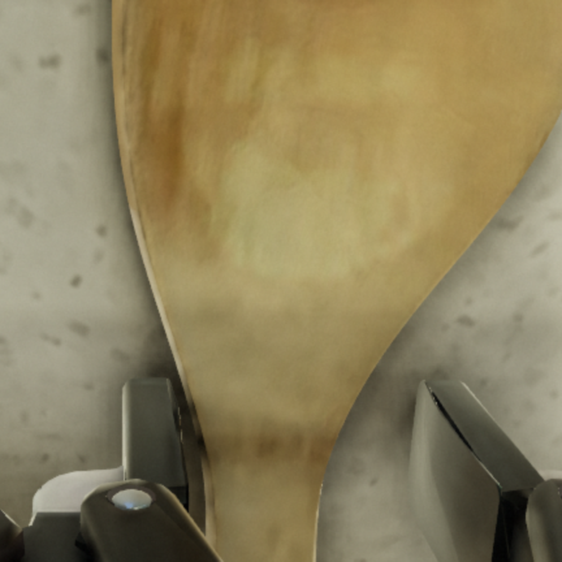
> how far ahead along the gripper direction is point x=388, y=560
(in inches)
0.4in
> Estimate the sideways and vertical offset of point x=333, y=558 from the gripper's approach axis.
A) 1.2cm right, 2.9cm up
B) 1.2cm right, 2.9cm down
B
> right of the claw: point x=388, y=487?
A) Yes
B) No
A
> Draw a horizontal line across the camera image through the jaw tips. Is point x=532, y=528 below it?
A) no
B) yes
B
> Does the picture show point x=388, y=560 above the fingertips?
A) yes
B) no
B
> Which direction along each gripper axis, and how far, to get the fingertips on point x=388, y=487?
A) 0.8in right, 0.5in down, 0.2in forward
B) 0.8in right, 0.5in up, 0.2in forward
A
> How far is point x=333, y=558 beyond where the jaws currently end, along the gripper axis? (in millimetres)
9mm
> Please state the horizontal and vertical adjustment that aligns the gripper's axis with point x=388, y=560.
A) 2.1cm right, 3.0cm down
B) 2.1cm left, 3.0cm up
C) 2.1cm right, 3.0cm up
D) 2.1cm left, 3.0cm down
A
